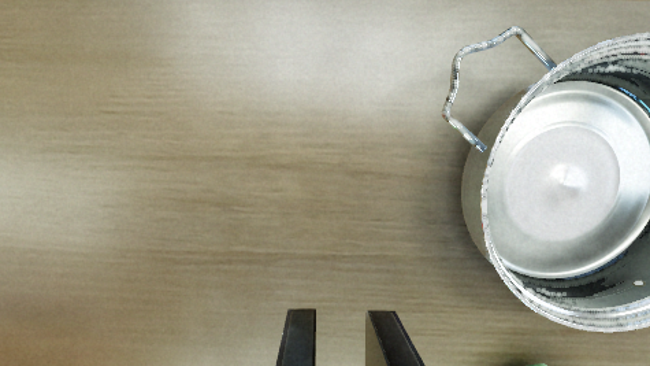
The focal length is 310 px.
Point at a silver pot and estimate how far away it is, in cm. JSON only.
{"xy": [608, 148], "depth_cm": 12.9}
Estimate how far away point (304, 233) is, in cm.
13.6
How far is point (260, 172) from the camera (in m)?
0.132
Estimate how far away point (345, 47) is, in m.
0.124
